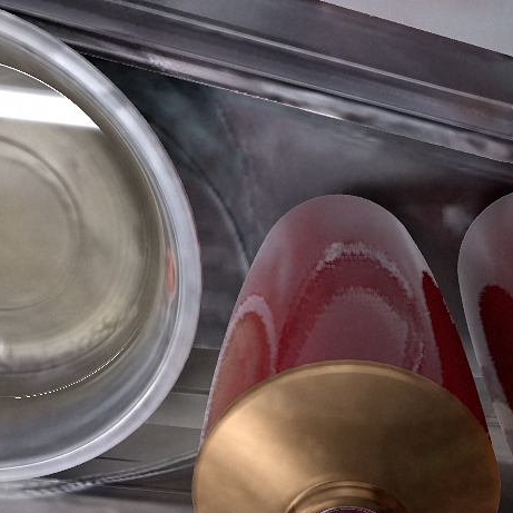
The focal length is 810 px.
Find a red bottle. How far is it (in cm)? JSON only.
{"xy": [326, 411], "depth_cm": 18.8}
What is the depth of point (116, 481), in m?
0.38
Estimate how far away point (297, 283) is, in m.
0.24
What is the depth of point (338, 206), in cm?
31.2
